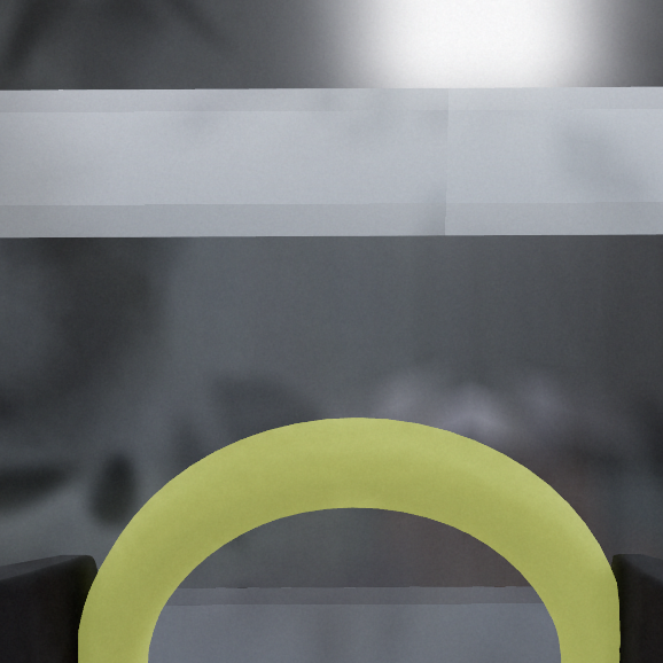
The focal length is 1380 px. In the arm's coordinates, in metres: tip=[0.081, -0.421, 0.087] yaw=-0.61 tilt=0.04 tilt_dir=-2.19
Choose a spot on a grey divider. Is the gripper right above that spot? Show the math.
Grey divider: pixel (454, 135)
Spot straight below the gripper: (393, 334)
Error right in the picture ≈ 0.007 m
Error up in the picture ≈ 0.030 m
Picture right, in the arm's axes = (cos(yaw), sin(yaw)) = (cos(-0.61), sin(-0.61)) = (0.820, -0.573)
Picture up, in the arm's axes = (-sin(yaw), cos(yaw)) = (0.573, 0.820)
Move = error right × picture right + error up × picture up = 0.007 × (0.820, -0.573) + 0.030 × (0.573, 0.820) = (0.023, 0.021) m
Goal = tip + move = (0.081, -0.421) + (0.023, 0.021) = (0.104, -0.400) m
Length of the move = √(0.023² + 0.021²) = 0.031 m
Lined up (within 0.02 m)? 0.031 ≥ 0.02, so no
